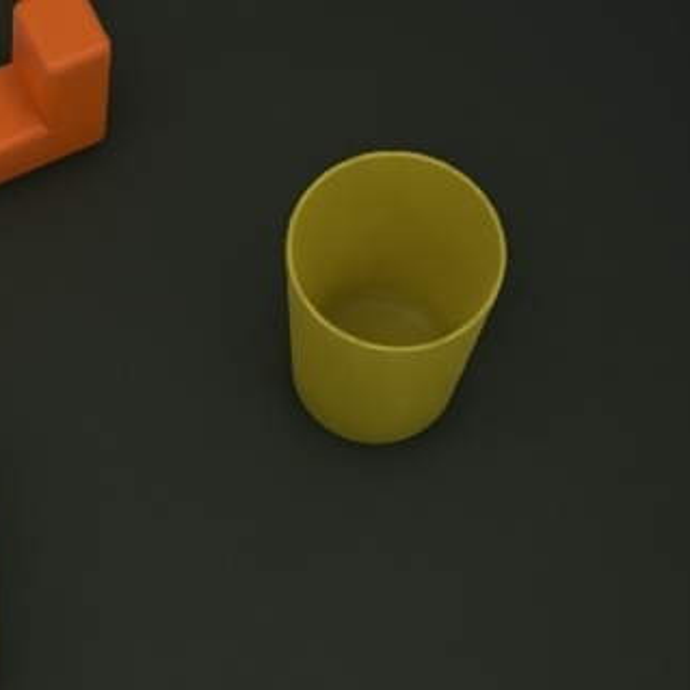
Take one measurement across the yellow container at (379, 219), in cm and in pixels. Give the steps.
Real size ≈ 6.8 cm
Edges: (288, 297), (495, 297)
Apparent size = 495 − 288 = 207 px
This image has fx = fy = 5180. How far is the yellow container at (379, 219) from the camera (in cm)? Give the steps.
Depth = focal length × real size / apparent size = 5180 × 6.8 / 207 = 170.2 cm
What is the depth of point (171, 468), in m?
1.768
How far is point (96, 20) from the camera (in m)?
1.748
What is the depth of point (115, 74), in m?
1.823
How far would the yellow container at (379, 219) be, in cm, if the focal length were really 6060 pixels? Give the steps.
Depth = focal length × real size / apparent size = 6060 × 6.8 / 207 = 199.1 cm
